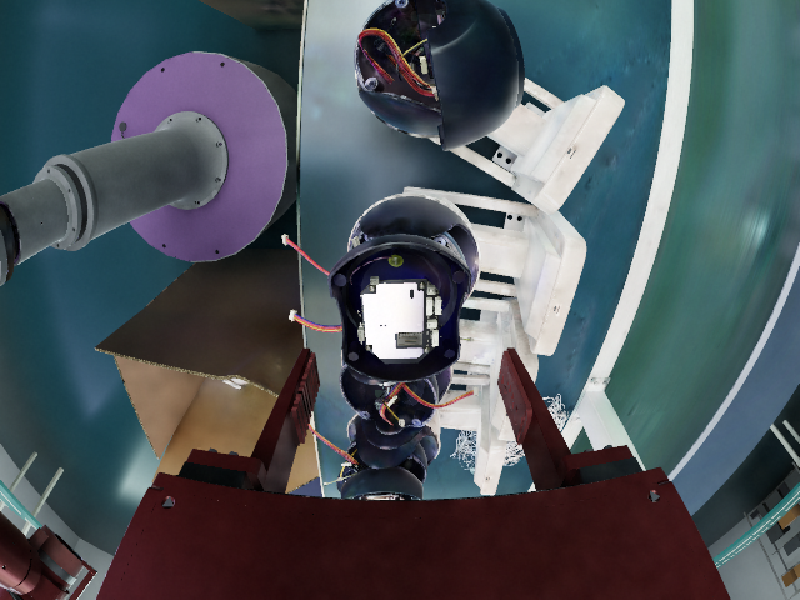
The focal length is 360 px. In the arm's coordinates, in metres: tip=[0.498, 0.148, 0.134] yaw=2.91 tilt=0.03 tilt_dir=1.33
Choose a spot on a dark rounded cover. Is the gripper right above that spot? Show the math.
Dark rounded cover: at (401, 331)
Going straight down, the gripper lands at: (406, 303)
Error right in the image ≈ -0.003 m
Error up in the image ≈ -0.020 m
Image right, in the arm's axes = (cos(yaw), sin(yaw)) = (cos(2.91), sin(2.91)) = (-0.973, 0.230)
Image up, in the arm's axes = (-sin(yaw), cos(yaw)) = (-0.230, -0.973)
Move = error right × image right + error up × image up = -0.003 × (-0.973, 0.230) + (-0.020) × (-0.230, -0.973) = (0.008, 0.019) m
Goal = tip + move = (0.498, 0.148) + (0.008, 0.019) = (0.506, 0.167) m
Distance to move = √(0.008² + 0.019²) = 0.021 m
Lined up (within 0.02 m)? 0.021 ≥ 0.02, so no
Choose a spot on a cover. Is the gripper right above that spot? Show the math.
Cover: at (471, 96)
Going straight down, the gripper lands at: (406, 303)
Error right in the image ≈ 0.028 m
Error up in the image ≈ 0.125 m
Image right, in the arm's axes = (cos(yaw), sin(yaw)) = (cos(2.91), sin(2.91)) = (-0.973, 0.230)
Image up, in the arm's axes = (-sin(yaw), cos(yaw)) = (-0.230, -0.973)
Move = error right × image right + error up × image up = 0.028 × (-0.973, 0.230) + 0.125 × (-0.230, -0.973) = (-0.056, -0.115) m
Goal = tip + move = (0.498, 0.148) + (-0.056, -0.115) = (0.442, 0.033) m
Distance to move = √((-0.056)² + (-0.115)²) = 0.128 m
Lined up (within 0.02 m)? 0.128 ≥ 0.02, so no
